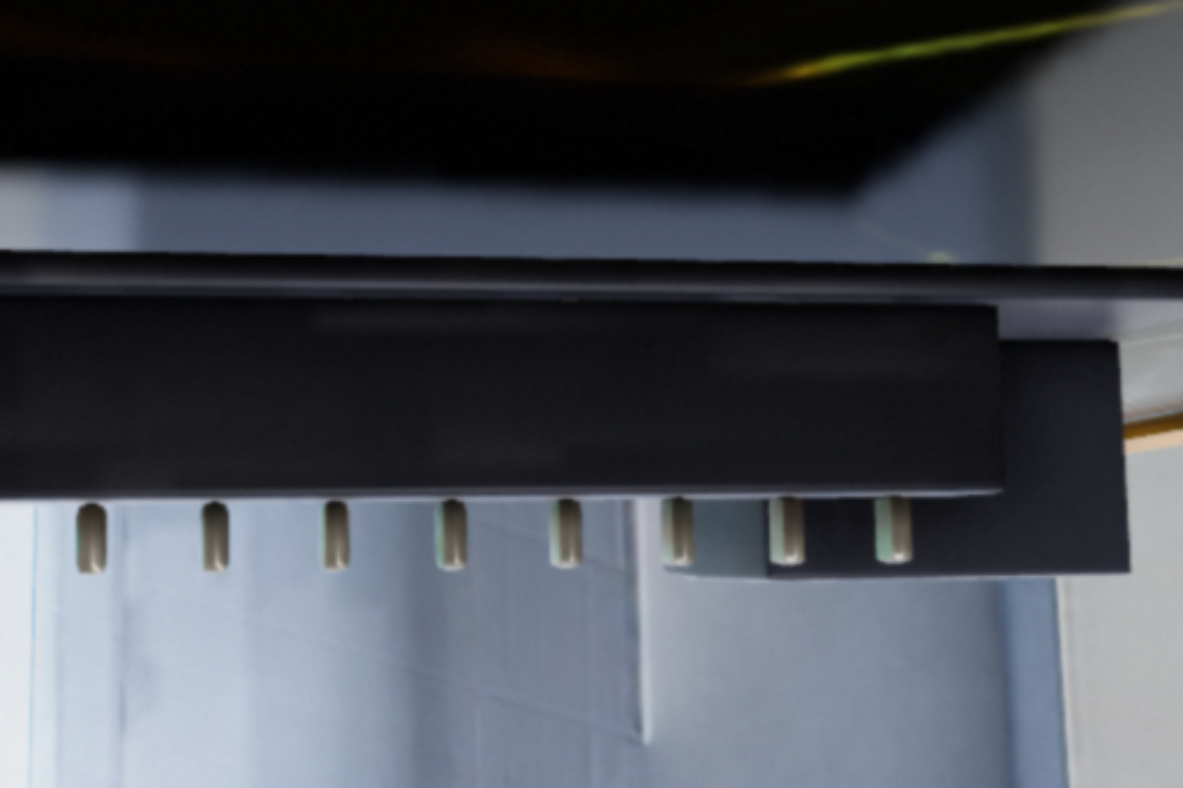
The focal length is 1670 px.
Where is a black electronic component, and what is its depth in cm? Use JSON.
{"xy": [946, 405], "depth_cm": 7.3}
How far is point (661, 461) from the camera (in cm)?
7.1
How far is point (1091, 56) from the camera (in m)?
0.070
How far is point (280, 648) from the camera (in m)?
1.260
